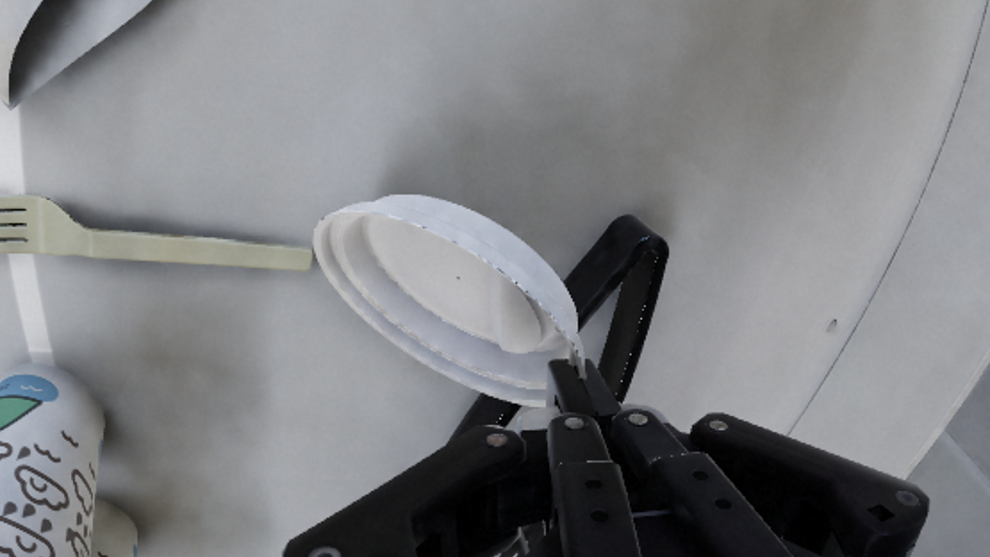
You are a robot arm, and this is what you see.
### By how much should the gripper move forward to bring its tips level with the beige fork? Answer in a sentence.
It's 2.2cm.

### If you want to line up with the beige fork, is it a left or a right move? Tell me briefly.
Left.

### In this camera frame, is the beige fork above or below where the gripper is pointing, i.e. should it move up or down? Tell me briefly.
Up.

